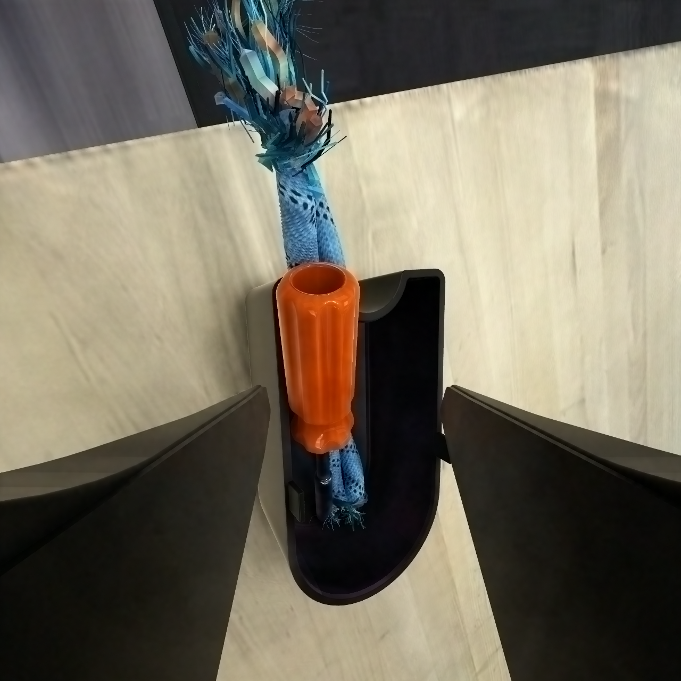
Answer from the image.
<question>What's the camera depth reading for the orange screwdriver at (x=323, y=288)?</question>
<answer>Around 152 mm.</answer>
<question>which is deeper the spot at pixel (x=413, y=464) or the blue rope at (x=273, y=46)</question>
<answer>The spot at pixel (x=413, y=464).</answer>
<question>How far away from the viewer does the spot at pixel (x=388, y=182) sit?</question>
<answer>Around 253 mm.</answer>
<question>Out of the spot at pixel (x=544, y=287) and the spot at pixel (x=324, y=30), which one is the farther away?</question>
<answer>The spot at pixel (x=324, y=30).</answer>
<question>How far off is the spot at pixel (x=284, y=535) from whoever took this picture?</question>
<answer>Around 191 mm.</answer>
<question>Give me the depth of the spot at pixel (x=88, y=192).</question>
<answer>Around 175 mm.</answer>
